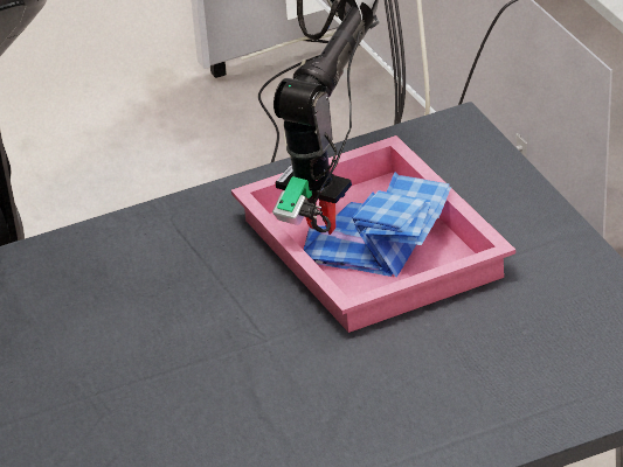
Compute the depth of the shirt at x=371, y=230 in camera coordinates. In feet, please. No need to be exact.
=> About 14 ft.
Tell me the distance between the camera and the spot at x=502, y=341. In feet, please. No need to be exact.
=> About 14 ft.
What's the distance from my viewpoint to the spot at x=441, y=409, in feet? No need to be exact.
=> Somewhere near 14 ft.
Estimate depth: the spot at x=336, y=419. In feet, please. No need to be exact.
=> Somewhere near 14 ft.
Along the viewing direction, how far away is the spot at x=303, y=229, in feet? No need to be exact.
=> About 15 ft.
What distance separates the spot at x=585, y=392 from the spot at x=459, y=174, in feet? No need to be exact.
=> It comes to 2 ft.
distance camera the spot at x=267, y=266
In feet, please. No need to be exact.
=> Roughly 15 ft.
